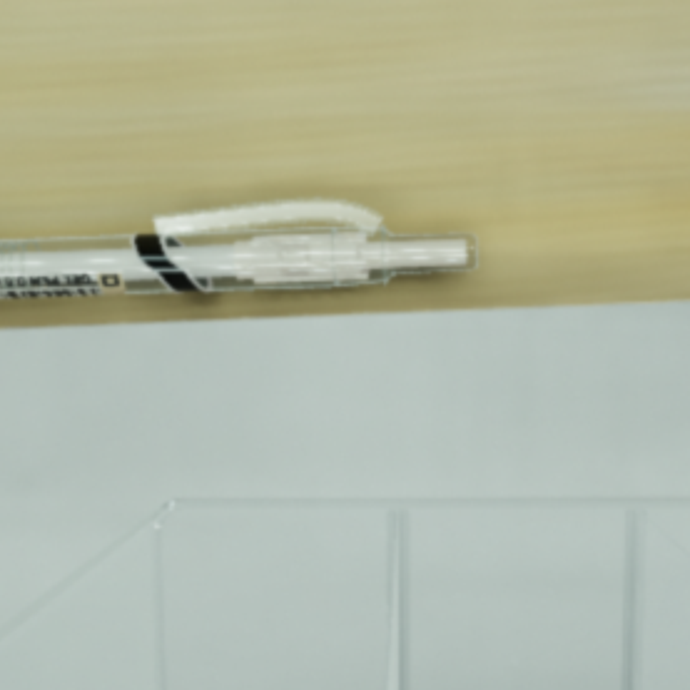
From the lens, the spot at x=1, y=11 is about 20.7 centimeters away.
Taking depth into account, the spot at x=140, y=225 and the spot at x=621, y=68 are 9.4 centimeters apart.
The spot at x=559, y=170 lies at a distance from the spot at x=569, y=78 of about 1.7 centimeters.
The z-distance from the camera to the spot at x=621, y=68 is 19.8 centimeters.
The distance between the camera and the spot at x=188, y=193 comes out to 20.6 centimeters.
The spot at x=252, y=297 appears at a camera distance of 20.6 centimeters.
